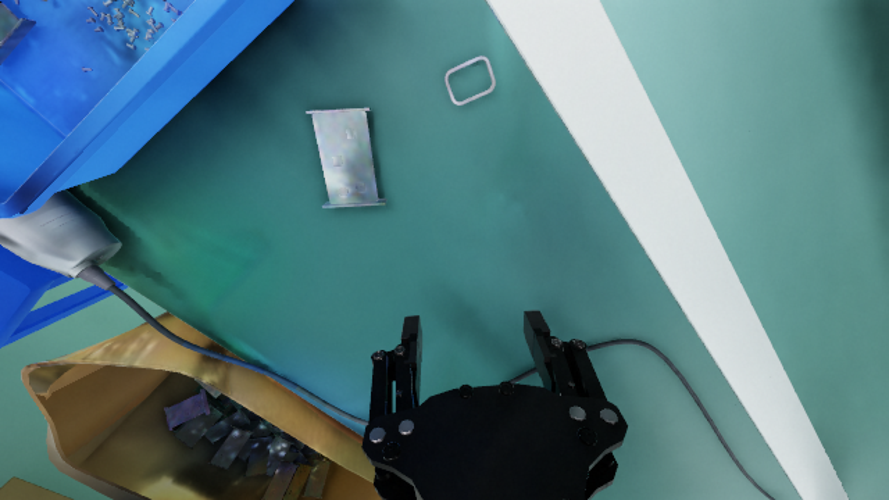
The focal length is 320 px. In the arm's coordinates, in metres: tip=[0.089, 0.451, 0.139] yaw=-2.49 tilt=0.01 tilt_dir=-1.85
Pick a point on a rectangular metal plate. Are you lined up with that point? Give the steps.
Rectangular metal plate: at (345, 178)
Where the gripper would land: (460, 253)
Gap right in the picture ≈ -0.078 m
Gap up in the picture ≈ 0.067 m
Picture right, in the arm's axes = (cos(yaw), sin(yaw)) = (cos(-2.49), sin(-2.49)) = (-0.795, -0.606)
Picture up, in the arm's axes = (-sin(yaw), cos(yaw)) = (0.606, -0.795)
Move = gap right × picture right + gap up × picture up = -0.078 × (-0.795, -0.606) + 0.067 × (0.606, -0.795) = (0.103, -0.006) m
Goal = tip + move = (0.089, 0.451) + (0.103, -0.006) = (0.192, 0.445) m
Length of the move = √(0.103² + (-0.006)²) = 0.103 m
Lined up (within 0.02 m)? 0.103 ≥ 0.02, so no
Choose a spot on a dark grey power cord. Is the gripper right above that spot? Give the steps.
Dark grey power cord: at (172, 336)
Where the gripper would land: (460, 253)
Gap right in the picture ≈ -0.228 m
Gap up in the picture ≈ -0.044 m
Picture right, in the arm's axes = (cos(yaw), sin(yaw)) = (cos(-2.49), sin(-2.49)) = (-0.795, -0.606)
Picture up, in the arm's axes = (-sin(yaw), cos(yaw)) = (0.606, -0.795)
Move = gap right × picture right + gap up × picture up = -0.228 × (-0.795, -0.606) + (-0.044) × (0.606, -0.795) = (0.155, 0.173) m
Goal = tip + move = (0.089, 0.451) + (0.155, 0.173) = (0.244, 0.624) m
Length of the move = √(0.155² + 0.173²) = 0.232 m
Lined up (within 0.02 m)? 0.232 ≥ 0.02, so no
